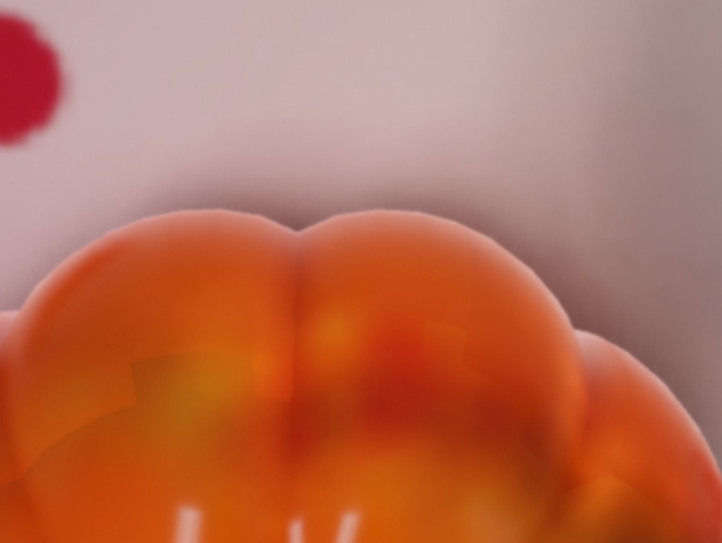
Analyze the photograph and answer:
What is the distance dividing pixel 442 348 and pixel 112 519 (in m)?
0.027

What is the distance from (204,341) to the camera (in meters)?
0.101

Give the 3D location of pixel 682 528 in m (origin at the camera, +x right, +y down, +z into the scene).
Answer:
(0.025, 0.020, 0.107)

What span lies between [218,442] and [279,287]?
1.5 centimetres

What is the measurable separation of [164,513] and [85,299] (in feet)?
0.064

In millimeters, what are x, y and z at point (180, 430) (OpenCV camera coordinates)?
(-13, 11, 98)

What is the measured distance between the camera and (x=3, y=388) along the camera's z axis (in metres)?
0.107

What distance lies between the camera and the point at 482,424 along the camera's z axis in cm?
10.0

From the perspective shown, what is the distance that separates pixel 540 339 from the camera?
107mm

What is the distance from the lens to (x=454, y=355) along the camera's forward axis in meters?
0.102

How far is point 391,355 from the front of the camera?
101 mm

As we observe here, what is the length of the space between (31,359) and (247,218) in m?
0.024

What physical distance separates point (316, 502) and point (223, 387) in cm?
1.1

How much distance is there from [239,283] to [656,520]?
3.7 cm

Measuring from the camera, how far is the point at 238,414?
0.099 metres

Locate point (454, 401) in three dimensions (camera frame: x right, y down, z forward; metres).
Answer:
(0.007, 0.010, 0.100)

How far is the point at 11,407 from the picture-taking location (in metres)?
0.105

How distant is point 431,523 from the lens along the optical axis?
97mm
